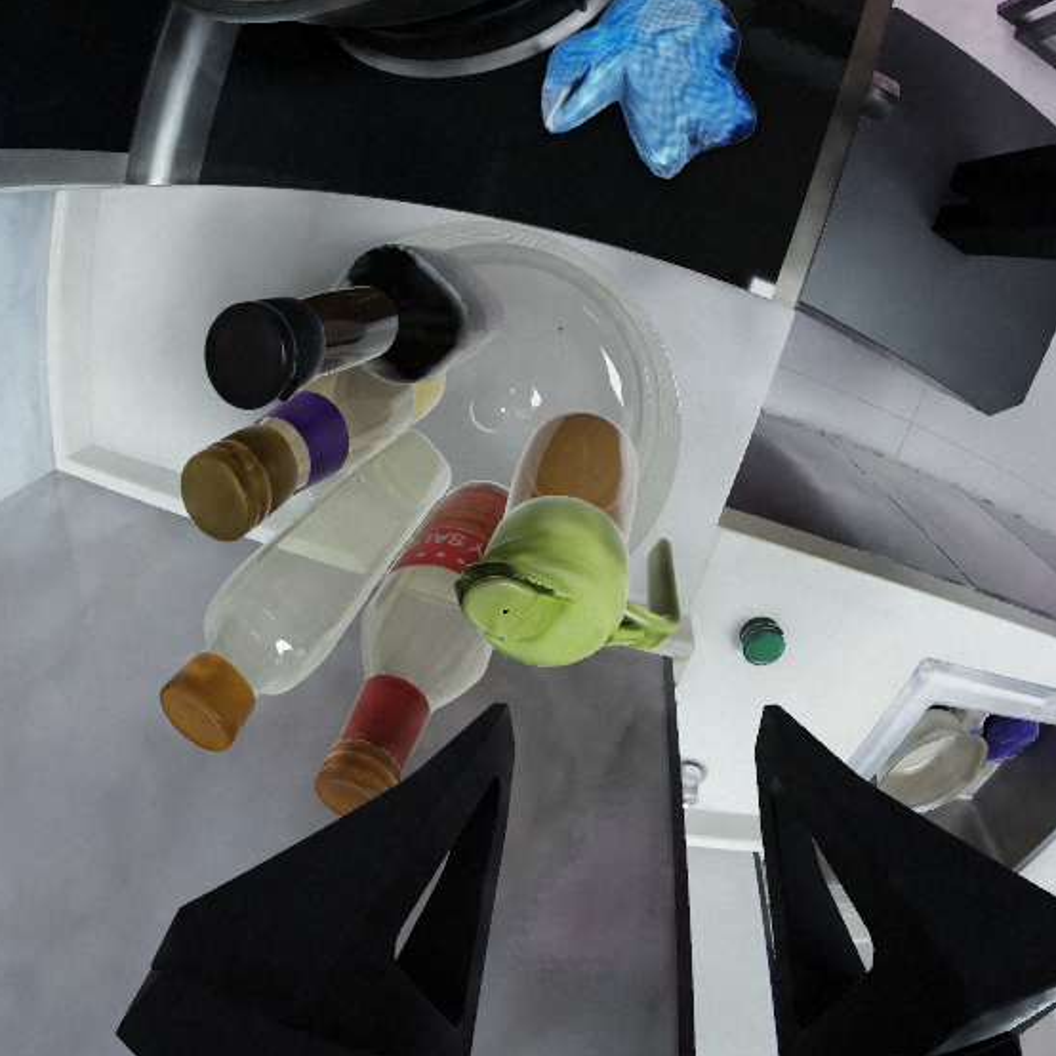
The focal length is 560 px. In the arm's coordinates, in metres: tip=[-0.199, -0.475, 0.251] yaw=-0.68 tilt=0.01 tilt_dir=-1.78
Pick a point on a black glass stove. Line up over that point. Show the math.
Black glass stove: pixel (479, 155)
Where the gripper would land: (629, 411)
Error right in the image ≈ -0.091 m
Error up in the image ≈ 0.170 m
Image right, in the arm's axes = (cos(yaw), sin(yaw)) = (cos(-0.68), sin(-0.68)) = (0.778, -0.629)
Image up, in the arm's axes = (-sin(yaw), cos(yaw)) = (0.629, 0.778)
Move = error right * image right + error up * image up = -0.091 * (0.778, -0.629) + 0.170 * (0.629, 0.778) = (0.036, 0.189) m
Target = tip + move = (-0.199, -0.475) + (0.036, 0.189) = (-0.163, -0.286) m
Length of the move = sqrt(0.036^2 + 0.189^2) = 0.192 m
Lined up before the move (within 0.02 m)? 0.192 >= 0.02, so no
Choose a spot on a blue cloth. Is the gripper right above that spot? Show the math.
Blue cloth: pixel (673, 60)
Where the gripper would land: (629, 411)
Error right in the image ≈ 0.029 m
Error up in the image ≈ 0.224 m
Image right, in the arm's axes = (cos(yaw), sin(yaw)) = (cos(-0.68), sin(-0.68)) = (0.778, -0.629)
Image up, in the arm's axes = (-sin(yaw), cos(yaw)) = (0.629, 0.778)
Move = error right * image right + error up * image up = 0.029 * (0.778, -0.629) + 0.224 * (0.629, 0.778) = (0.163, 0.156) m
Target = tip + move = (-0.199, -0.475) + (0.163, 0.156) = (-0.036, -0.319) m
Length of the move = sqrt(0.163^2 + 0.156^2) = 0.226 m
Lined up (within 0.02 m)? 0.226 >= 0.02, so no
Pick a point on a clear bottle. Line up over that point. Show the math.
Clear bottle: pixel (269, 622)
Where the gripper would land: (629, 411)
Error right in the image ≈ -0.132 m
Error up in the image ≈ -0.022 m
Image right, in the arm's axes = (cos(yaw), sin(yaw)) = (cos(-0.68), sin(-0.68)) = (0.778, -0.629)
Image up, in the arm's axes = (-sin(yaw), cos(yaw)) = (0.629, 0.778)
Move = error right * image right + error up * image up = -0.132 * (0.778, -0.629) + (-0.022) * (0.629, 0.778) = (-0.117, 0.066) m
Target = tip + move = (-0.199, -0.475) + (-0.117, 0.066) = (-0.316, -0.409) m
Length of the move = sqrt((-0.117)^2 + 0.066^2) = 0.134 m
Lined up before the move (within 0.02 m)? 0.134 >= 0.02, so no
